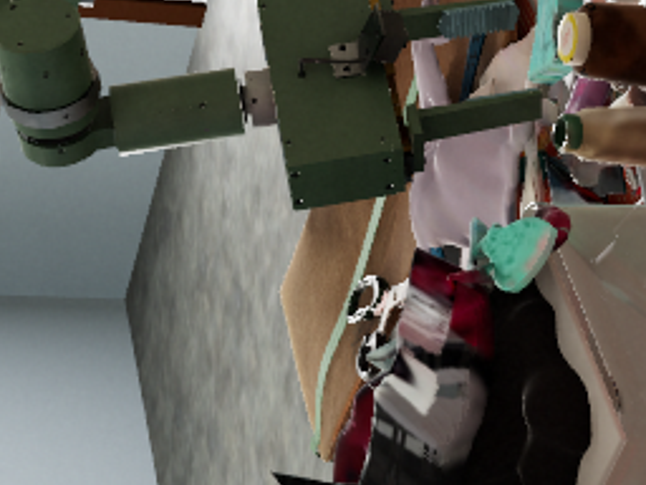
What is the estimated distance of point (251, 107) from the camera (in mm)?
1301

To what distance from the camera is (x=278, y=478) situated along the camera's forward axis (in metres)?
1.26

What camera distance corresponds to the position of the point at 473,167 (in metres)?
1.63

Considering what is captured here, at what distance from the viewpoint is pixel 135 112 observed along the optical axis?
1294mm

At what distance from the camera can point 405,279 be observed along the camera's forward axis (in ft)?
6.15

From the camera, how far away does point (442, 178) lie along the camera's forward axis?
165.9cm

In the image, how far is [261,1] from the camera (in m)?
1.34

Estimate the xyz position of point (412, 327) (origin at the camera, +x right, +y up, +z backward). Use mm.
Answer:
(51, -49, -1205)

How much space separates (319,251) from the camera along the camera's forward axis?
2129 millimetres

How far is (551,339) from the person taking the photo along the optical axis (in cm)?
116.5

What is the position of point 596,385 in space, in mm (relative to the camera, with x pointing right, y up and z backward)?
(147, -77, -1120)
